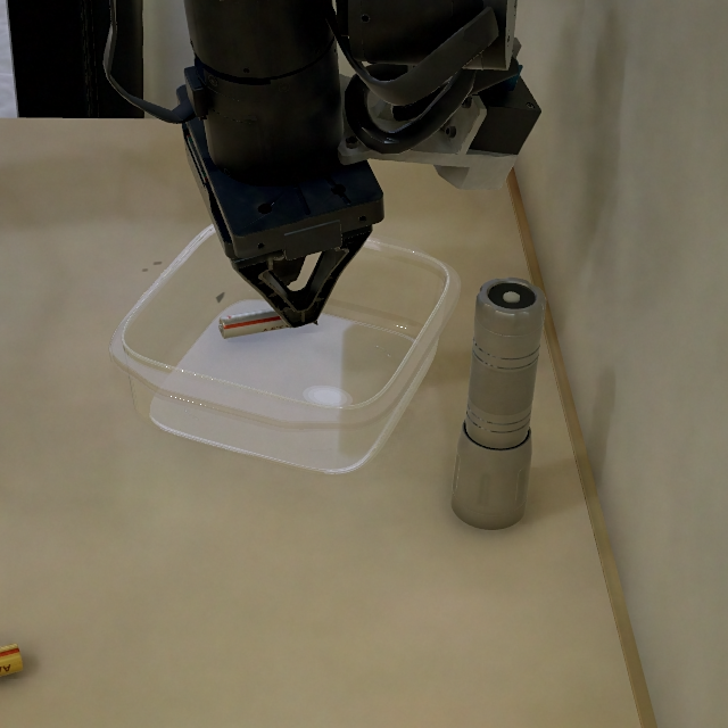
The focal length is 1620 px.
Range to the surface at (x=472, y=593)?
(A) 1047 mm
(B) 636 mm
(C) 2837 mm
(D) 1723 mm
B
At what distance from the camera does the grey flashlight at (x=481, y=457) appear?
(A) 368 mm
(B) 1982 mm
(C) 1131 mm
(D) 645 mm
D
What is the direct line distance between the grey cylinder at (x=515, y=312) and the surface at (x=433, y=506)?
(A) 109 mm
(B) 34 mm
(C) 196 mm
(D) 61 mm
A
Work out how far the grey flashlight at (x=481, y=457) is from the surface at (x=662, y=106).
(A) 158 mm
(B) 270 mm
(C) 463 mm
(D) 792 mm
A
